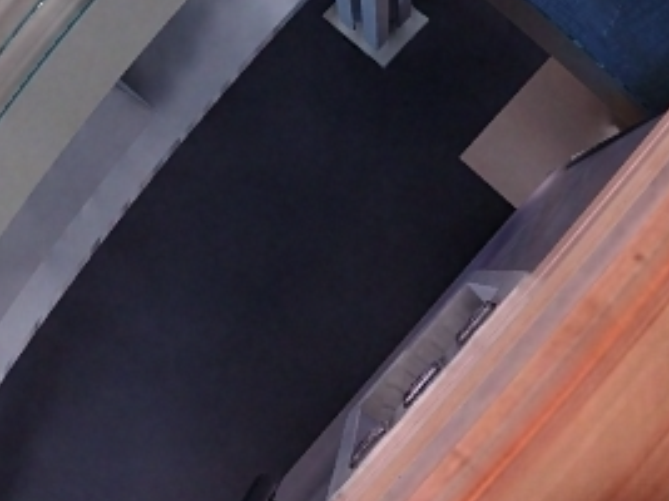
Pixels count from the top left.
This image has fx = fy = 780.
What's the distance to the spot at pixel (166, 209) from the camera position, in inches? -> 26.6
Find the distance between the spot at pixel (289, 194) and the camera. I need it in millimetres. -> 669
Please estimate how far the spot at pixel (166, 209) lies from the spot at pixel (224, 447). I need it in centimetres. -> 21.2
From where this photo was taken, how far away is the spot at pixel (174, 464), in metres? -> 0.671
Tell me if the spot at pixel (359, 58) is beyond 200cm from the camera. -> nope
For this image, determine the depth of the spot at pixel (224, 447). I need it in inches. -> 26.3
